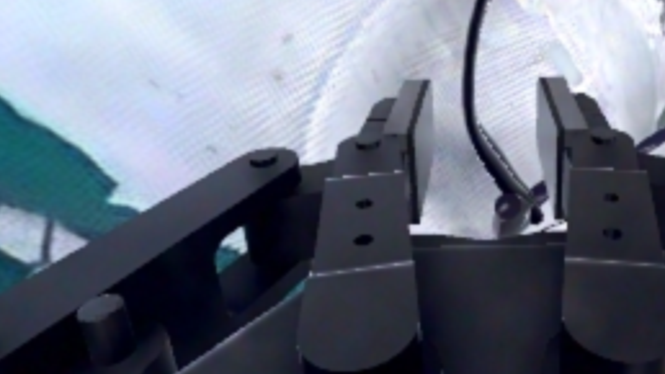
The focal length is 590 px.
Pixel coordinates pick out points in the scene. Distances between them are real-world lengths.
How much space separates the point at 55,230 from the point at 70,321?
8.6 centimetres

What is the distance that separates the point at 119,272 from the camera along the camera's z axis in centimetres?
9.2

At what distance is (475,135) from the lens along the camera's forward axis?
0.175 meters

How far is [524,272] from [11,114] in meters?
0.122

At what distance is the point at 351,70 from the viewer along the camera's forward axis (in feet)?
0.599

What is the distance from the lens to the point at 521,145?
228mm

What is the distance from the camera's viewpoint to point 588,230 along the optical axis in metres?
0.073

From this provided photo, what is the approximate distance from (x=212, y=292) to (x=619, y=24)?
208 millimetres

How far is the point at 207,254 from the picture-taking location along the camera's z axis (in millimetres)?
102

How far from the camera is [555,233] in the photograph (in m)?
0.085

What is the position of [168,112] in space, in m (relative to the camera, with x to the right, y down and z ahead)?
(-0.038, -0.020, 0.166)

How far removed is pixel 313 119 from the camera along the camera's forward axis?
0.184 metres

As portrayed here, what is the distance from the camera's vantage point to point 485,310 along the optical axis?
7.3 centimetres

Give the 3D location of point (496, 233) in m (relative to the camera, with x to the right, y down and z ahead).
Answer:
(0.055, 0.015, 0.189)

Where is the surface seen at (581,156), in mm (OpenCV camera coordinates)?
(46, -5, 100)
